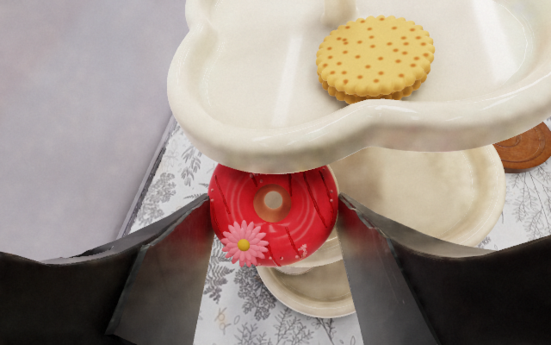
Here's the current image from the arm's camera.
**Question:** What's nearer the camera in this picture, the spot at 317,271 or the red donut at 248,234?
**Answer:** the red donut at 248,234

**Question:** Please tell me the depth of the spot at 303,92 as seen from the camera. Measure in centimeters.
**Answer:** 12.9 centimeters

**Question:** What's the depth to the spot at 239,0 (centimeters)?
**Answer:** 18.1 centimeters

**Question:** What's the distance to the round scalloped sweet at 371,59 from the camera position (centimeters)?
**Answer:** 11.5 centimeters

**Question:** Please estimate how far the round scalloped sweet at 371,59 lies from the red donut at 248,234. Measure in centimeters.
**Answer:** 9.1 centimeters

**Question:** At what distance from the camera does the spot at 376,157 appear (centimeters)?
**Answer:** 22.9 centimeters

